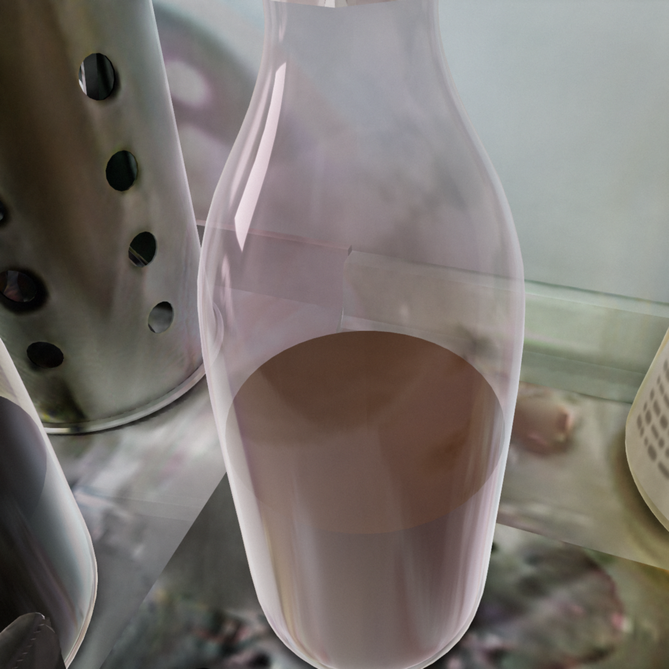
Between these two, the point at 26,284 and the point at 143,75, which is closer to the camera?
the point at 143,75

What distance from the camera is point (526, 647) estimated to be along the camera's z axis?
194 mm

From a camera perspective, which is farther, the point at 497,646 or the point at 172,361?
the point at 172,361

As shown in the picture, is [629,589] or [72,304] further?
[72,304]

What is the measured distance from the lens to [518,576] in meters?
0.211

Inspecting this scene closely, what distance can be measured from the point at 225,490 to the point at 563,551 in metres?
0.112

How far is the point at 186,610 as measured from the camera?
0.207 meters

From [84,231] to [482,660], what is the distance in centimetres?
17.1

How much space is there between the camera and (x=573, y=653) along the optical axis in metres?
0.192

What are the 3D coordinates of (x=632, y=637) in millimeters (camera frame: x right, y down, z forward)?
(82, 84, 194)

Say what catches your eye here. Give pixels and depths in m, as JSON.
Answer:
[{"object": "glass bottle", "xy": [342, 381], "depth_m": 0.118}]

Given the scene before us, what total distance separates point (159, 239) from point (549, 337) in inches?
6.05

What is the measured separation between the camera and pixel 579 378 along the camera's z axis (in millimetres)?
278

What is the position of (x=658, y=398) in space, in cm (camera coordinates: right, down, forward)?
(9.7, 1.9, 21.0)

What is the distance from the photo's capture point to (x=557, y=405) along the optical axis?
268 mm

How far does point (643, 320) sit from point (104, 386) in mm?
201

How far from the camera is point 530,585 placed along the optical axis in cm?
20.8

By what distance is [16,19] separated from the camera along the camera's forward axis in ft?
0.583
